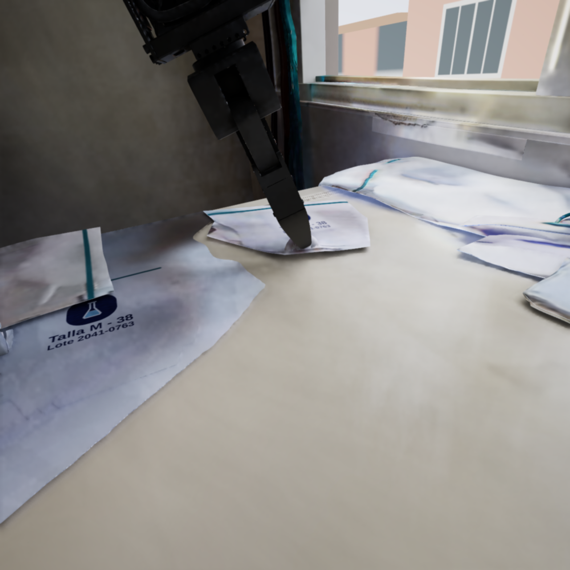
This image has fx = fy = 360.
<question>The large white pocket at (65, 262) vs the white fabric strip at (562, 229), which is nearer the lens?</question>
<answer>the white fabric strip</answer>
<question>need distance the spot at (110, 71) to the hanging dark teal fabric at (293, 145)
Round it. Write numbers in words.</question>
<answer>fifty-six centimetres</answer>
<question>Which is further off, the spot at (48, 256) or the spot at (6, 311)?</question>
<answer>the spot at (48, 256)</answer>
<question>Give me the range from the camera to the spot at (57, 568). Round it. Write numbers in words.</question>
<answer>fourteen centimetres</answer>
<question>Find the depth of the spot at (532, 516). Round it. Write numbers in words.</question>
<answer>fifteen centimetres</answer>
